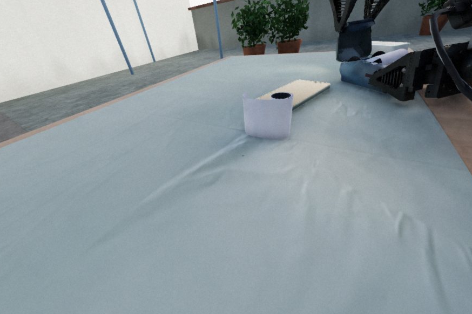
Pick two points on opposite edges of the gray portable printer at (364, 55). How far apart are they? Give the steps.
Physical span ≈ 14.4 cm
Opposite edges: (358, 85), (372, 18)
Apparent span = √((372 − 358)² + (85 − 18)²) = 68 px
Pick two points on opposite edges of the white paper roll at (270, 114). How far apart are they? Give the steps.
Physical span ≈ 6.3 cm
Opposite edges: (244, 114), (291, 115)
Apparent span = √((291 − 244)² + (115 − 114)²) = 47 px
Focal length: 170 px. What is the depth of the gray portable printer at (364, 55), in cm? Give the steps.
Depth = focal length × physical span / apparent span = 170 × 14.4 / 68 = 36.0 cm
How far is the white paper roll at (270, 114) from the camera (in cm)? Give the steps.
Depth = focal length × physical span / apparent span = 170 × 6.3 / 47 = 22.8 cm
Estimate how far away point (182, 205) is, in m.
0.168
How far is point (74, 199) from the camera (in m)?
0.193
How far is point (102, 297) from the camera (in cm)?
11.5
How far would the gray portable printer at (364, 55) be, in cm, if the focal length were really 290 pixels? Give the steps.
Depth = focal length × physical span / apparent span = 290 × 14.4 / 68 = 61.4 cm
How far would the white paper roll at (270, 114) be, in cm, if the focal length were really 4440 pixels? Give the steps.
Depth = focal length × physical span / apparent span = 4440 × 6.3 / 47 = 595.1 cm
